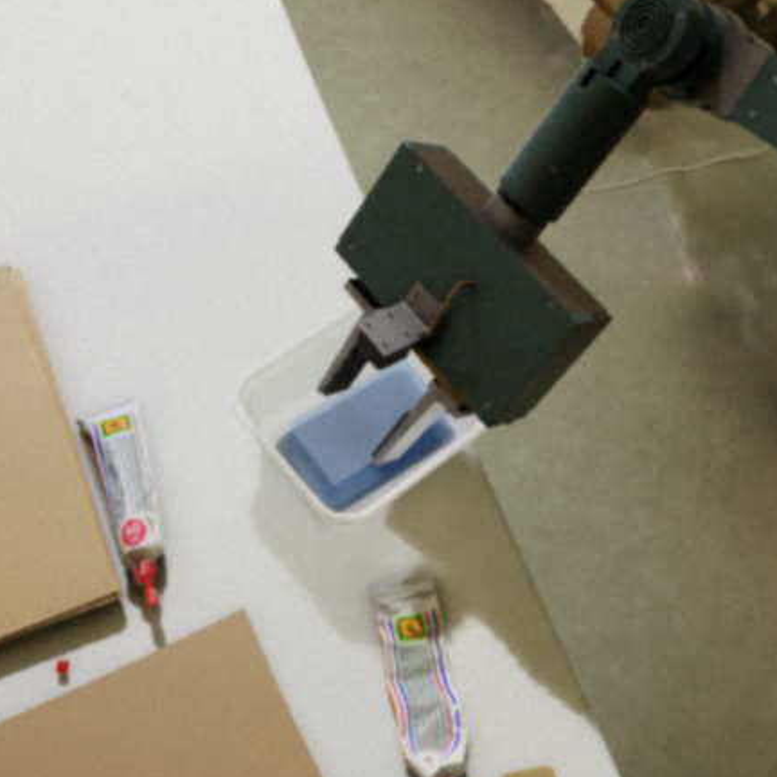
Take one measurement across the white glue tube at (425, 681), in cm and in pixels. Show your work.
Real span ≈ 4.0 cm
Endpoints: (387, 690), (453, 675)
Apparent span = sqrt((453 - 387)^2 + (690 - 675)^2) = 68 px
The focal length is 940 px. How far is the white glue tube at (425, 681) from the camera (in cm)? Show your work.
Depth = focal length * real span / apparent span = 940 * 4.0 / 68 = 55.3 cm
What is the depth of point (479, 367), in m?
0.523
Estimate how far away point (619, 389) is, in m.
1.595
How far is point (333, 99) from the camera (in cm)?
187.5
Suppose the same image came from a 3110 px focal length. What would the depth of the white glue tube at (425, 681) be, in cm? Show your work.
Depth = focal length * real span / apparent span = 3110 * 4.0 / 68 = 182.9 cm
